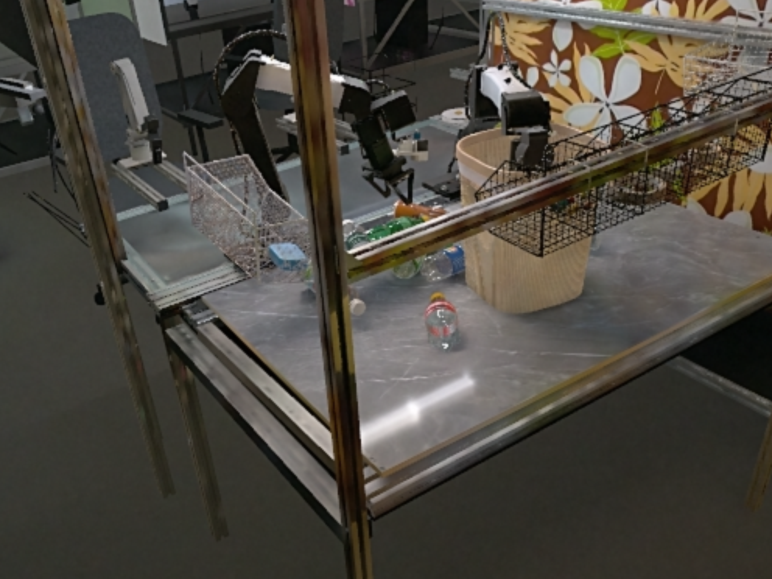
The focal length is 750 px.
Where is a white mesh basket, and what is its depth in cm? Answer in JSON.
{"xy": [238, 262], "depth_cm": 114.9}
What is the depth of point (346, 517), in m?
1.09
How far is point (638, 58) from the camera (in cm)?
177.3
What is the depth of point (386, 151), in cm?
161.7
